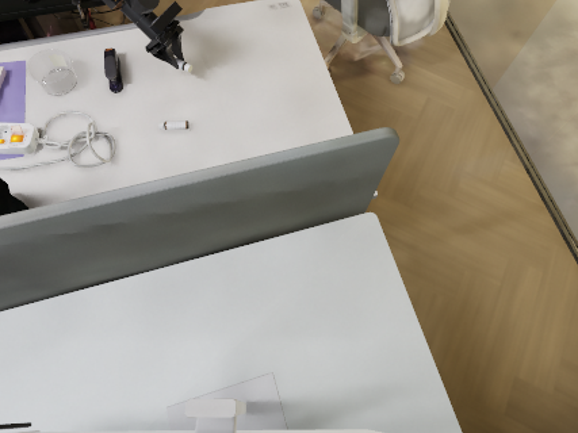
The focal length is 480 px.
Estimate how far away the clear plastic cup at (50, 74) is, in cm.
136.0
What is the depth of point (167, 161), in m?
1.300
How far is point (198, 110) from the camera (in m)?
1.380
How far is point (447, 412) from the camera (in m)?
1.090
